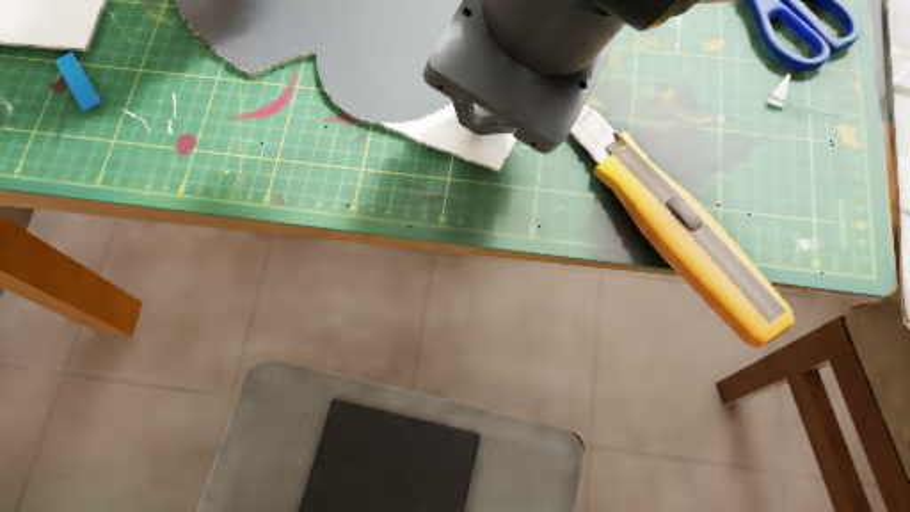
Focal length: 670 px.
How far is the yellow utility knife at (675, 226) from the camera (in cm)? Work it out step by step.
Actual span ≈ 3.2 cm
Endpoints: (654, 247), (700, 204)
Span in pixels = √((700 − 654)² + (247 − 204)²) = 63 px
Distance = focal length × actual span ÷ span in pixels = 670 × 3.2 ÷ 63 = 34.0 cm
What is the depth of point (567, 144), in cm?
37.6
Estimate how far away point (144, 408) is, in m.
1.07
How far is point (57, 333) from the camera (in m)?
1.12
